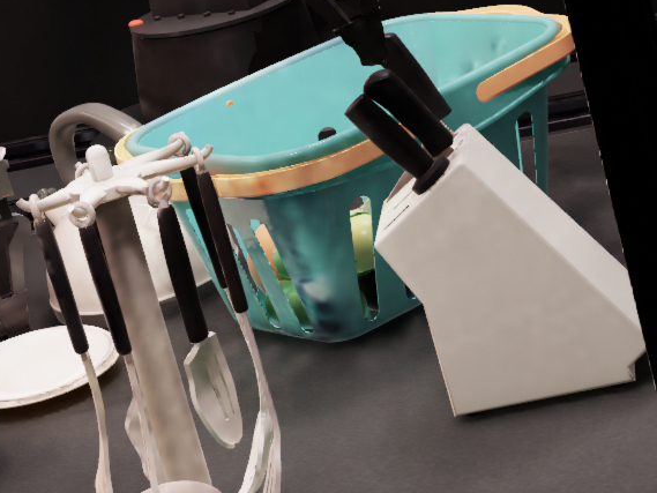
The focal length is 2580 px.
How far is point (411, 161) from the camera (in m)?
1.274
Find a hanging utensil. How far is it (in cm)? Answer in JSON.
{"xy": [215, 213], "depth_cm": 113.6}
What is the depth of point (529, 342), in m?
1.292
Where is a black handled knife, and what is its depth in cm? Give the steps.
Pixel: (394, 89)
Edges: (401, 123), (422, 102)
Size in pixels = √((422 − 401)² + (123 − 102)²) = 30 px
True size ≈ 1.5 cm
Distance from the camera = focal length × true size ÷ size in pixels = 2580 × 1.5 ÷ 30 = 129.0 cm
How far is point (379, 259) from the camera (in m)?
1.447
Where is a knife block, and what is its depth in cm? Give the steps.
Pixel: (483, 259)
Edges: (451, 154), (565, 394)
Size in pixels = √((565 − 451)² + (394 − 154)²) = 266 px
True size ≈ 13.6 cm
Distance from the camera = focal length × true size ÷ size in pixels = 2580 × 13.6 ÷ 266 = 131.9 cm
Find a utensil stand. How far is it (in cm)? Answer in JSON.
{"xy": [171, 441], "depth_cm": 115.8}
